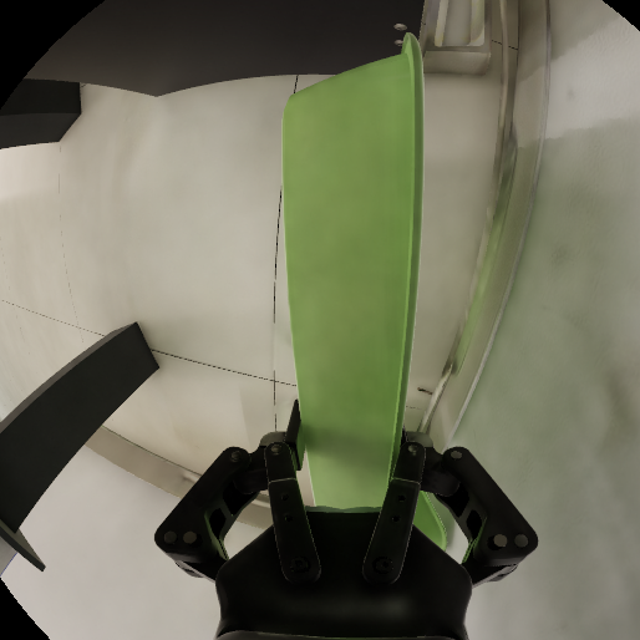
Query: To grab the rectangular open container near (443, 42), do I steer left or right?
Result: Right
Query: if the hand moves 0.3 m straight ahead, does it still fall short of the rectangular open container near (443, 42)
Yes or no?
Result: No
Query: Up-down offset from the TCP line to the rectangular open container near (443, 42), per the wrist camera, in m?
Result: 0.361 m up
